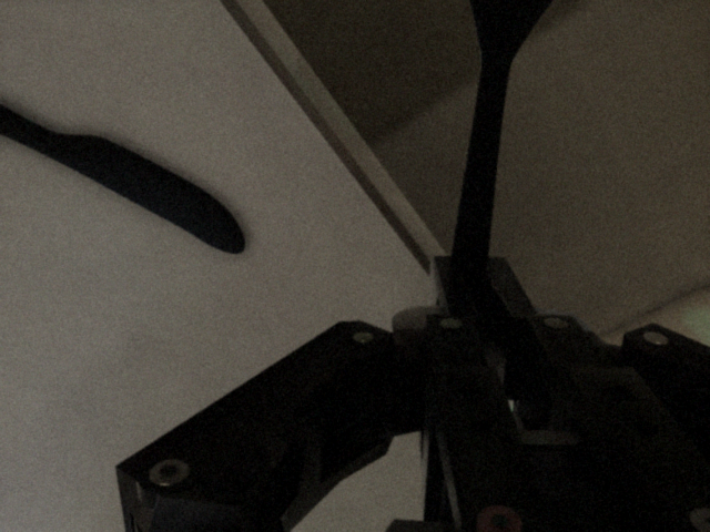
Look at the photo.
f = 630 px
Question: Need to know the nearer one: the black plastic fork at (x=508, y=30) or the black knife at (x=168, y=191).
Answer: black plastic fork

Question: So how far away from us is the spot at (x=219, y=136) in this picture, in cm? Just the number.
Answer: 19.1

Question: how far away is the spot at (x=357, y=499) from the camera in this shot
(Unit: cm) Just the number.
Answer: 28.0

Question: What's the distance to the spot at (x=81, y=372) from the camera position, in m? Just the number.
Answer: 0.239

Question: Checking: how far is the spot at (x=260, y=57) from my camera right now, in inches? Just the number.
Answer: 7.1

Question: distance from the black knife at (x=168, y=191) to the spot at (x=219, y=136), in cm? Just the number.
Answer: 2.4

